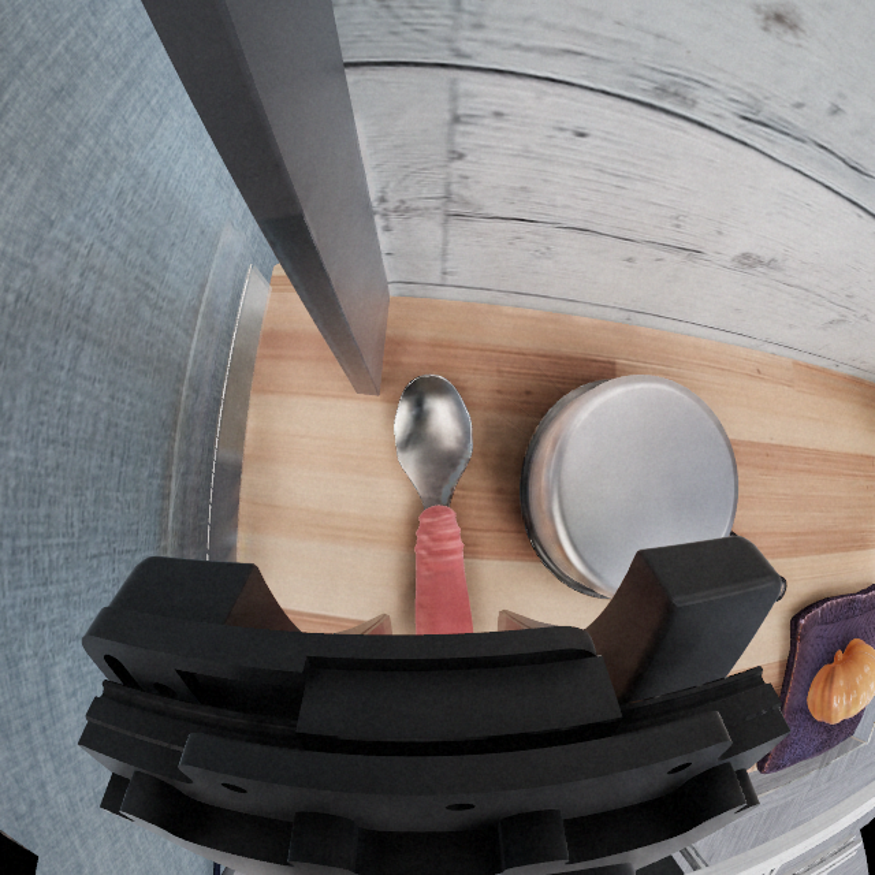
Is the silver metal pan at column 658, row 449 less than 20 cm from where the fingers end?
A) No
B) Yes
B)
need to line up on the spoon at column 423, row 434, how much each way
A) 0.8 cm left, 5.3 cm down
B) 0.8 cm left, 5.3 cm up
B)
What's the remaining forward stroke to the spoon?
A) 2.0 cm
B) 1.3 cm
C) 3.3 cm
D) 5.3 cm
D)
I need to center on the point at column 514, row 483. Shift left or right?
A) left
B) right
B)
State whether the point at column 644, row 535 appears left or right of the gripper.
A) left
B) right
B)
Camera frame question: should the TCP go up or down to point at the point at column 451, row 527?
A) down
B) up
B)
What side-to-side motion aligns the claw with the point at column 451, row 527? [cm]
0.3 cm right
What's the image-vertical offset of the point at column 514, row 483 from the gripper's line in the wrist camera?
A) 3.4 cm down
B) 3.4 cm up
B)
